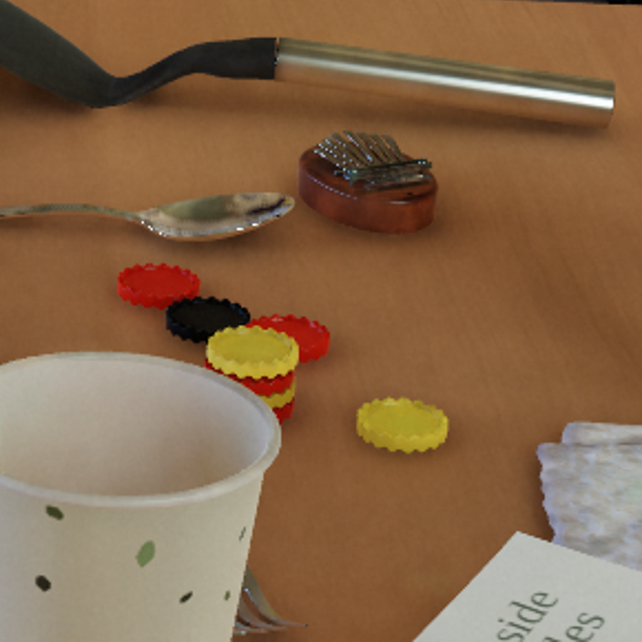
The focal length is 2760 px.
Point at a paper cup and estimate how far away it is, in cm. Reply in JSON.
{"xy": [54, 547], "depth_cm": 69.4}
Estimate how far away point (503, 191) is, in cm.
120.2
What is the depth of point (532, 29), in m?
1.42
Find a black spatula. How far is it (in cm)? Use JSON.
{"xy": [488, 89], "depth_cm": 126.9}
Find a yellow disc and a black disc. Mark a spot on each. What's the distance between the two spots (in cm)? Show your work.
Yellow disc: at (375, 419), depth ~ 97.7 cm
Black disc: at (202, 326), depth ~ 104.0 cm
Offset in the image plane ~ 7.0 cm
Depth offset = 104.0 - 97.7 = 6.3 cm
Straight-line distance = sqrt(offset in the image plane**2 + depth offset**2) = sqrt(7.0**2 + 6.3**2) = 9.4 cm
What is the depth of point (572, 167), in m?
1.24
